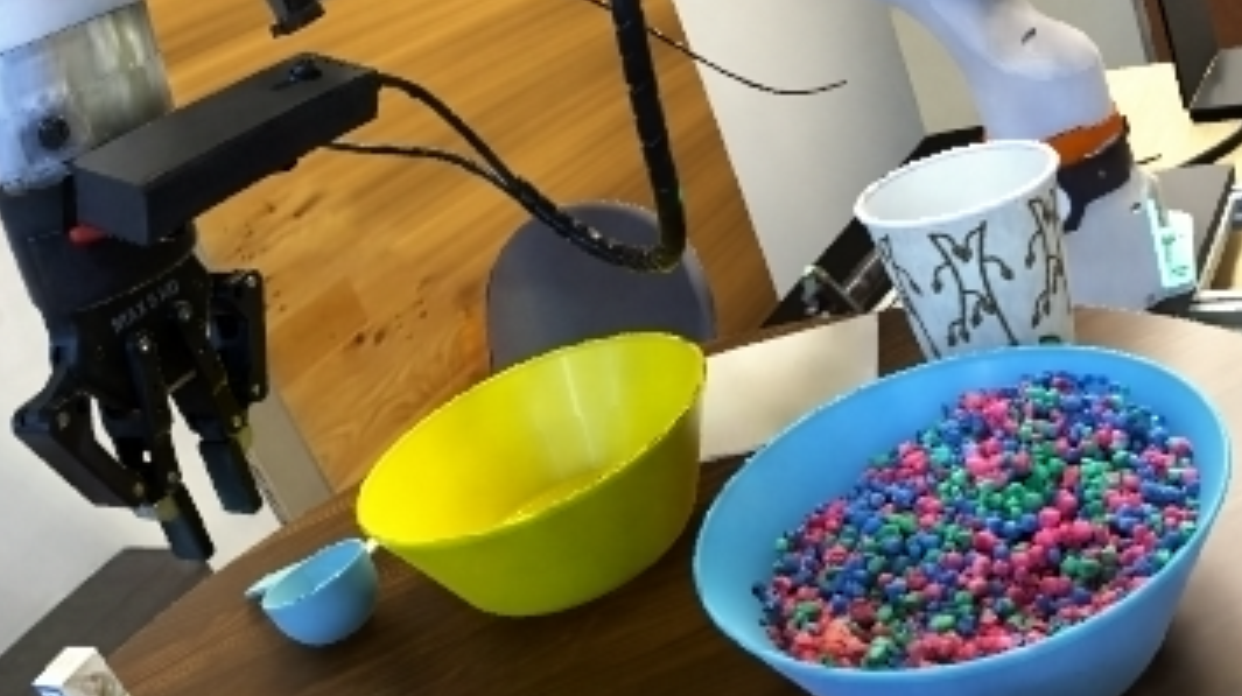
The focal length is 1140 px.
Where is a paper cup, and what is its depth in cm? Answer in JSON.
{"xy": [942, 250], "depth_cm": 43.3}
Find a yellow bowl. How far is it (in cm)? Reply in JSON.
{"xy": [575, 515], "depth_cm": 44.7}
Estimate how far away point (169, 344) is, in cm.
42.9
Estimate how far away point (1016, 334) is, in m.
0.451
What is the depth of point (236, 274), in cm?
46.6
